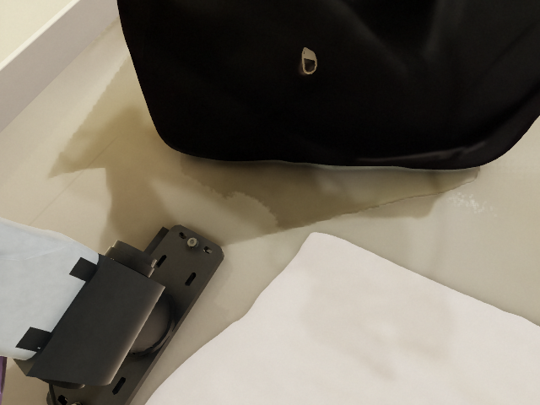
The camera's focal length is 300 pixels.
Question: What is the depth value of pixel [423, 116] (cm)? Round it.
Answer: 29

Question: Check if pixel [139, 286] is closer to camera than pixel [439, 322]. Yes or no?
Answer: yes

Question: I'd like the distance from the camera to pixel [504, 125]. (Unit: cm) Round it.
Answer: 31

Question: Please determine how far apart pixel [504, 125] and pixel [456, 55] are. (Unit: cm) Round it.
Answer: 12

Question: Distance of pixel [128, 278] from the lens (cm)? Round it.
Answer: 19

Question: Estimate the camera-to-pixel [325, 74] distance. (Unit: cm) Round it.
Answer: 27

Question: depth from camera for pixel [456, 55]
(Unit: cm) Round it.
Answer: 24

